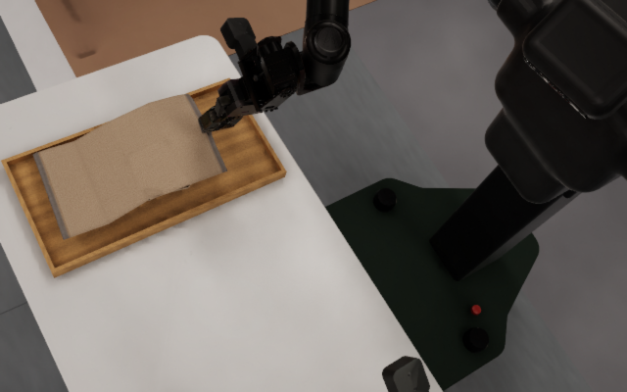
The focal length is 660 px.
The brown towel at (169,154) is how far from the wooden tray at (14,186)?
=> 0.30 m
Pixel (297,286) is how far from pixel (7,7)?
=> 1.75 m
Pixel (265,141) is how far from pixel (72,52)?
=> 1.27 m
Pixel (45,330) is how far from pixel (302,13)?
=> 1.78 m
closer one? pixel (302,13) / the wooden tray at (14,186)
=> The wooden tray at (14,186)
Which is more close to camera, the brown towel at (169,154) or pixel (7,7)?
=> The brown towel at (169,154)
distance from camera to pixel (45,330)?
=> 1.19 m
